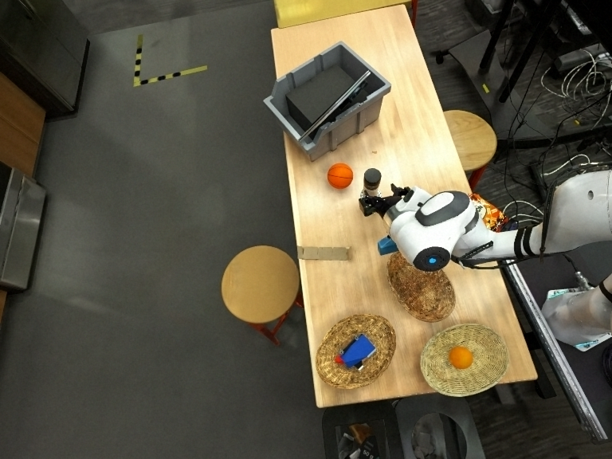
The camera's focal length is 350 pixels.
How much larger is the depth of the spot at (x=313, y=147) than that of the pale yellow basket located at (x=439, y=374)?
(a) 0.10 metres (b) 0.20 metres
(b)
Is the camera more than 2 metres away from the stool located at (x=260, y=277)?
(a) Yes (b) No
(b)
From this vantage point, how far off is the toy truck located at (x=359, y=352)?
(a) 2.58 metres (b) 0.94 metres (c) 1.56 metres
(b)
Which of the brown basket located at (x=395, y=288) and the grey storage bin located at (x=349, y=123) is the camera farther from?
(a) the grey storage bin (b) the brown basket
(a)
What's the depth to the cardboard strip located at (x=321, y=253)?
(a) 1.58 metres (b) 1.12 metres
(b)
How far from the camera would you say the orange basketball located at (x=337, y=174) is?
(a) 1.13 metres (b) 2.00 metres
(a)
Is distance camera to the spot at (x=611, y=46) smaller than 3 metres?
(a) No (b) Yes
(b)
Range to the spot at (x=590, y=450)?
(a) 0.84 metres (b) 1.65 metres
(b)
